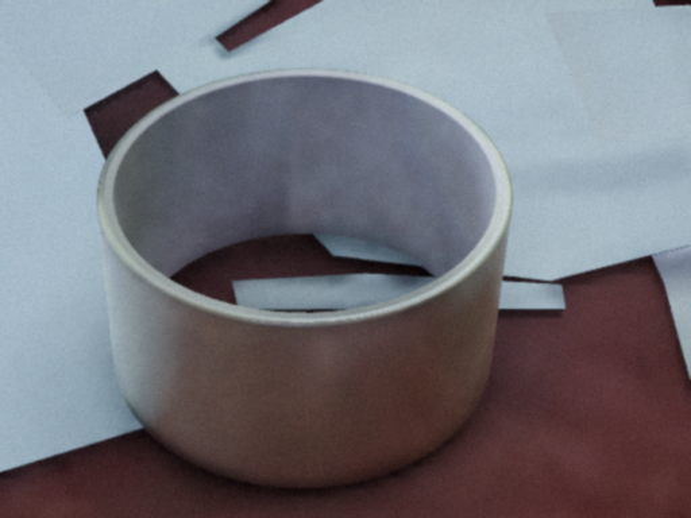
Input: Is the distance from the camera to the spot at pixel (x=622, y=480) smaller than the distance from the camera to the spot at pixel (x=536, y=37)?
Output: yes
Input: Can you measure the spot at pixel (x=464, y=410) to the spot at pixel (x=103, y=69)?
Output: 17.4cm
Input: Determine whether the spot at pixel (x=103, y=69) is positioned farther from the camera than the tape roll near (x=163, y=184).
Output: yes
Input: Depth of the spot at pixel (x=464, y=410) from the viewer?
Output: 31.6cm
Input: depth of the spot at pixel (x=626, y=375)
Output: 33.2cm
Input: Can you estimate how far the tape roll near (x=163, y=184) is from the spot at pixel (x=622, y=480)?
Output: 12.5cm
Input: which one is more distant the spot at pixel (x=504, y=93) or the spot at pixel (x=361, y=425)
Output: the spot at pixel (x=504, y=93)
